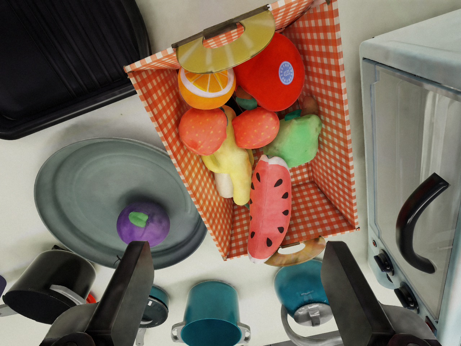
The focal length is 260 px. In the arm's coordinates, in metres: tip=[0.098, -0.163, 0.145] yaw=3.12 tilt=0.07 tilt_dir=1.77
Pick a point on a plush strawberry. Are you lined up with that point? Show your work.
Plush strawberry: pixel (245, 125)
Going straight down, the gripper lands at: (229, 94)
Gap right in the picture ~ 0.016 m
Gap up in the picture ~ -0.020 m
Picture right, in the arm's axes = (cos(yaw), sin(yaw)) = (cos(3.12), sin(3.12)) = (-1.000, 0.022)
Picture up, in the arm's axes = (-sin(yaw), cos(yaw)) = (-0.022, -1.000)
Move = gap right * picture right + gap up * picture up = 0.016 * (-1.000, 0.022) + (-0.020) * (-0.022, -1.000) = (-0.016, 0.020) m
Goal = tip + move = (0.098, -0.163) + (-0.016, 0.020) = (0.082, -0.143) m
Distance to move = sqrt((-0.016)**2 + 0.020**2) = 0.026 m
Lined up (within 0.02 m)? 0.026 >= 0.02, so no
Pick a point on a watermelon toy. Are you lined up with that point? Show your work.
Watermelon toy: pixel (272, 204)
Going straight down, the gripper lands at: (229, 94)
Gap right in the picture ~ 0.050 m
Gap up in the picture ~ -0.108 m
Picture right, in the arm's axes = (cos(yaw), sin(yaw)) = (cos(3.12), sin(3.12)) = (-1.000, 0.022)
Picture up, in the arm's axes = (-sin(yaw), cos(yaw)) = (-0.022, -1.000)
Move = gap right * picture right + gap up * picture up = 0.050 * (-1.000, 0.022) + (-0.108) * (-0.022, -1.000) = (-0.048, 0.109) m
Goal = tip + move = (0.098, -0.163) + (-0.048, 0.109) = (0.050, -0.054) m
Distance to move = sqrt((-0.048)**2 + 0.109**2) = 0.119 m
Lined up (within 0.02 m)? 0.119 >= 0.02, so no
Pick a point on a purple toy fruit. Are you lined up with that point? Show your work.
Purple toy fruit: pixel (151, 225)
Going straight down, the gripper lands at: (229, 94)
Gap right in the picture ~ -0.111 m
Gap up in the picture ~ -0.172 m
Picture right, in the arm's axes = (cos(yaw), sin(yaw)) = (cos(3.12), sin(3.12)) = (-1.000, 0.022)
Picture up, in the arm's axes = (-sin(yaw), cos(yaw)) = (-0.022, -1.000)
Move = gap right * picture right + gap up * picture up = -0.111 * (-1.000, 0.022) + (-0.172) * (-0.022, -1.000) = (0.115, 0.170) m
Goal = tip + move = (0.098, -0.163) + (0.115, 0.170) = (0.213, 0.007) m
Distance to move = sqrt(0.115**2 + 0.170**2) = 0.205 m
Lined up (within 0.02 m)? 0.205 >= 0.02, so no
